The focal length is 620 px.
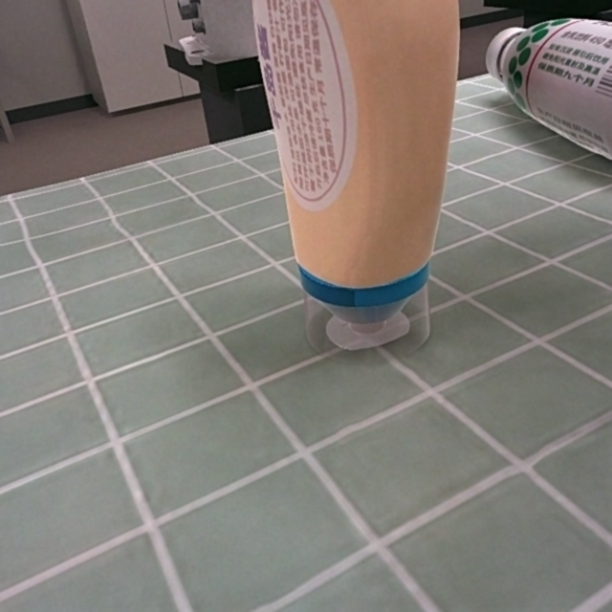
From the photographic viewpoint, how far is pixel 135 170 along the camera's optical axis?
0.435 meters

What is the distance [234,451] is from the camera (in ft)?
0.625

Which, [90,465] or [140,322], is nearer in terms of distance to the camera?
[90,465]

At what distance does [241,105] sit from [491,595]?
57.9 centimetres

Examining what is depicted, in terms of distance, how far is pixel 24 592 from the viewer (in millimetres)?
156

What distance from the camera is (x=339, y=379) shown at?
215 mm

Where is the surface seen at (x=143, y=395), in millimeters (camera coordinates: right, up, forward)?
(-57, -31, 219)

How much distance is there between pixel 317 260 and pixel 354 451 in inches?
2.47

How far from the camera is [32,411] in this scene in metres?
0.218

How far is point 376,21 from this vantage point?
0.153 m

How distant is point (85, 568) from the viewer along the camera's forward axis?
0.160 metres

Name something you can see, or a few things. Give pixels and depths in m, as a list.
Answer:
- beige sauce bottle (358, 104): 0.165 m

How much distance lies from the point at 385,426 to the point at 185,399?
0.230ft

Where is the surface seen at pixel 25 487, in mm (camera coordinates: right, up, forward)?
(-84, -54, 187)

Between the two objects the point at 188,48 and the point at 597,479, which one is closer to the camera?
the point at 597,479

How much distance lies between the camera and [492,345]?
0.730 feet

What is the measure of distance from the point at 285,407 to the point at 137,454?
4.9cm

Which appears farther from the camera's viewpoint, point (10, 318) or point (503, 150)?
point (503, 150)
